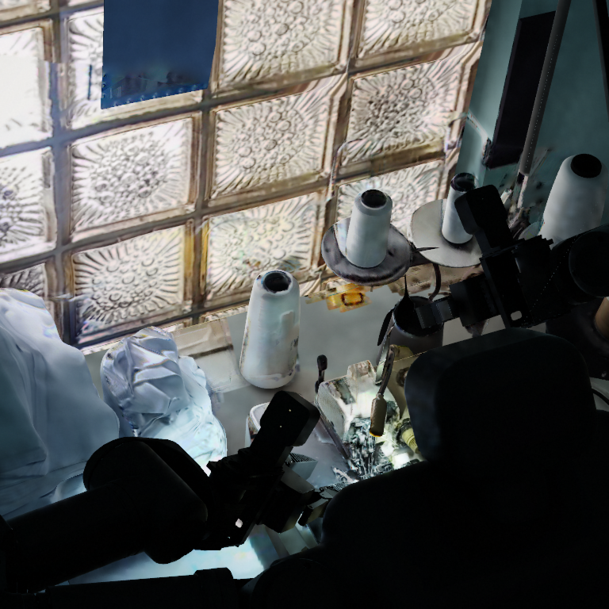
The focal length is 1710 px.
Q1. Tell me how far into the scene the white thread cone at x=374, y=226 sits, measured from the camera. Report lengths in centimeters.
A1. 219

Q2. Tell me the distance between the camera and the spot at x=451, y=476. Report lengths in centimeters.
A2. 162

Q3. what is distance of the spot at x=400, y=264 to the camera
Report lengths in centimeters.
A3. 226

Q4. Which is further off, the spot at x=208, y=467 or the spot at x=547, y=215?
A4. spot at x=547, y=215

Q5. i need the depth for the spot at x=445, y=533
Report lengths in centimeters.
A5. 157

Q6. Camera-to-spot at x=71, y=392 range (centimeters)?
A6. 201

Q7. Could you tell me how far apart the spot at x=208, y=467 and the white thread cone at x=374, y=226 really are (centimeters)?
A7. 53

